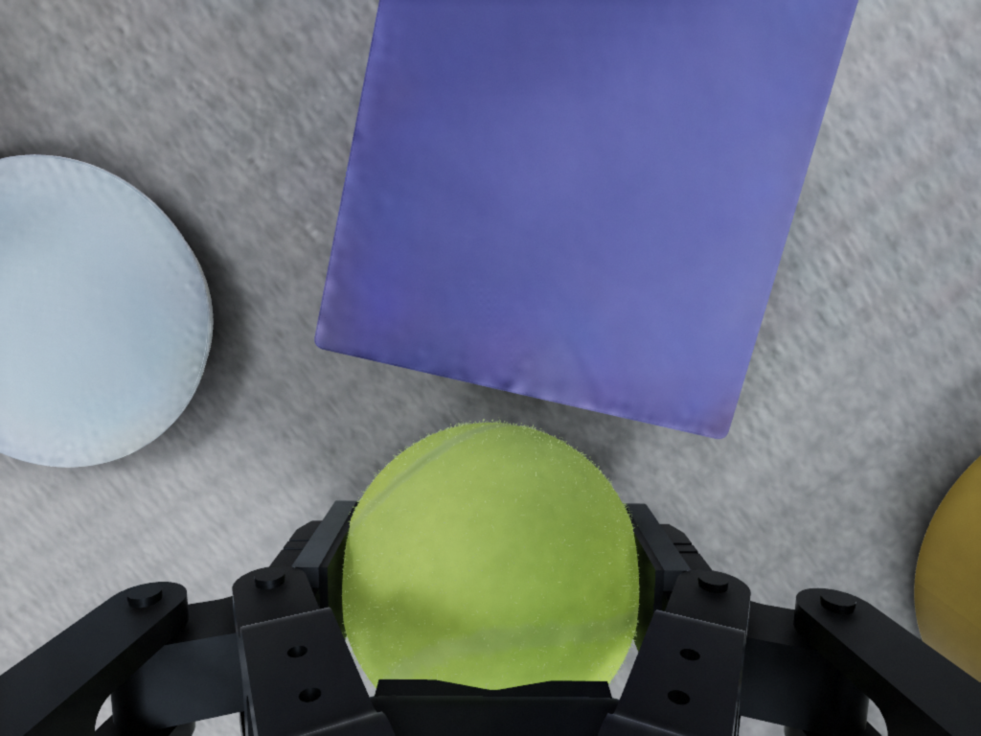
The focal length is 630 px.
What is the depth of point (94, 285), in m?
0.154
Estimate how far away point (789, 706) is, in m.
0.100
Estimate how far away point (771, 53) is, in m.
0.092
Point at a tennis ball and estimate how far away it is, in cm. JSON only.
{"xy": [483, 520], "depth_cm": 11.3}
